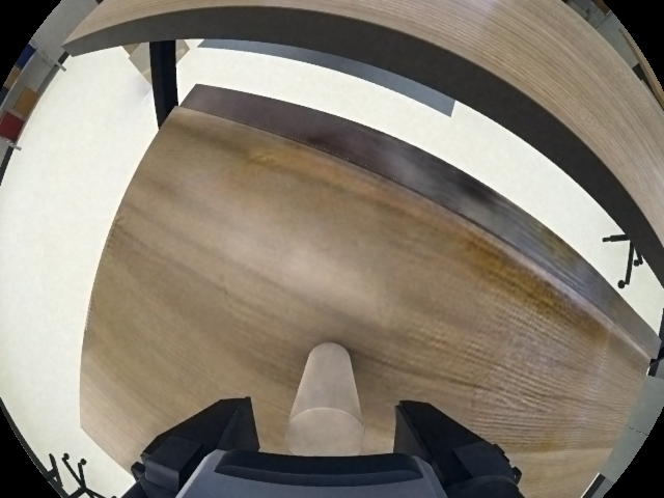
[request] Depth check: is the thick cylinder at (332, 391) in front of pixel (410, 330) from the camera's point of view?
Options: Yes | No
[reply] Yes
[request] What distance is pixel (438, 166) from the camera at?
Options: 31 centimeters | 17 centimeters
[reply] 17 centimeters
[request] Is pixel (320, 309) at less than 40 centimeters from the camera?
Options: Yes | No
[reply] Yes
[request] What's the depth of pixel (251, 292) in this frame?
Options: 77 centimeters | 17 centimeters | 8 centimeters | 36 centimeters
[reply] 17 centimeters
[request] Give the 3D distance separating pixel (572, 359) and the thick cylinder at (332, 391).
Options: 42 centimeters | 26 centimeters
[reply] 26 centimeters
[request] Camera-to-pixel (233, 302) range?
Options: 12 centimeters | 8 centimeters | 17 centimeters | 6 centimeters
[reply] 17 centimeters
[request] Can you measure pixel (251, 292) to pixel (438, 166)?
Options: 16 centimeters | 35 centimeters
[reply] 16 centimeters
